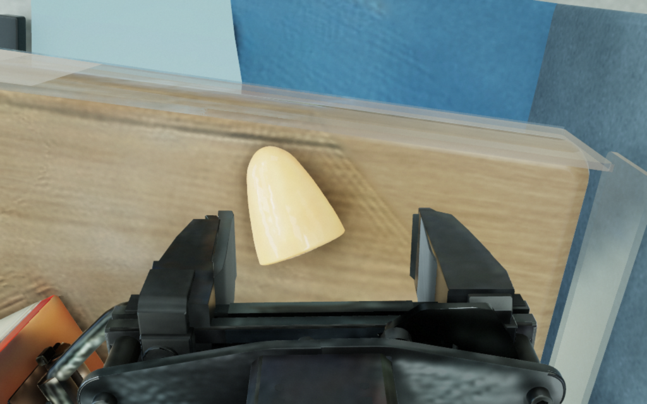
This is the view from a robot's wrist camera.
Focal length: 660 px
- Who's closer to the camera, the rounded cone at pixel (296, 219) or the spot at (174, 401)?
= spot at (174, 401)
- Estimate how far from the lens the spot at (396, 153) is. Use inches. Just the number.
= 10.8
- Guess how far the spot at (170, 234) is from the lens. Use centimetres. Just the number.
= 29.1
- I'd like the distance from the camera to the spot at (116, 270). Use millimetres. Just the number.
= 298
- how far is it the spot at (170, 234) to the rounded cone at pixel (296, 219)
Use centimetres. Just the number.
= 6.9
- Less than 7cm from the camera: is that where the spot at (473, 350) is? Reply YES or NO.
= NO.
